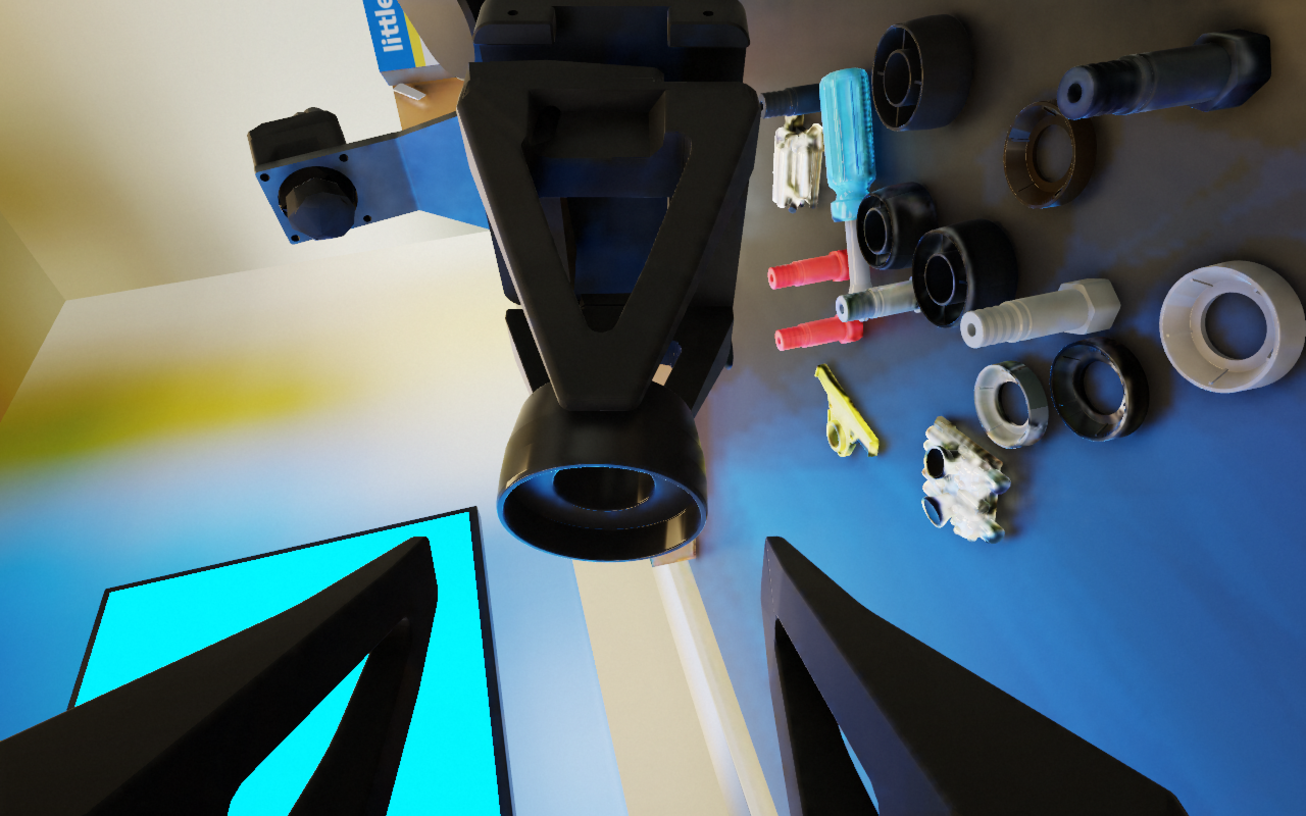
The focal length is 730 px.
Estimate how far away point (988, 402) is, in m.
0.341
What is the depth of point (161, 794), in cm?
6.3
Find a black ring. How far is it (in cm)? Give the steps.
Position in the image: (1073, 412)
Edges: (1087, 338), (1112, 439)
Apparent size = sqrt((1112 - 1087)^2 + (439 - 338)^2) = 104 px
Physical size: about 3.8 cm
Depth = focal length * physical size / apparent size = 730 * 3.8 / 104 = 26.7 cm
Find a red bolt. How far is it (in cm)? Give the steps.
Position in the image: (851, 330)
Edges: (775, 336), (862, 326)
Apparent size = sqrt((862 - 775)^2 + (336 - 326)^2) = 88 px
Physical size: about 5.5 cm
Depth = focal length * physical size / apparent size = 730 * 5.5 / 88 = 45.6 cm
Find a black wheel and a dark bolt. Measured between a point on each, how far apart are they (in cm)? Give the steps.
Black wheel: at (544, 481), depth: about 15.1 cm
Dark bolt: at (1226, 73), depth: about 19.6 cm
Offset across the image: about 20.6 cm
Depth offset = 19.6 - 15.1 = 4.5 cm
Straight-line distance = sqrt(offset across the image^2 + depth offset^2) = sqrt(20.6^2 + 4.5^2) = 21.1 cm
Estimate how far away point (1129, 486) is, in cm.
27.4
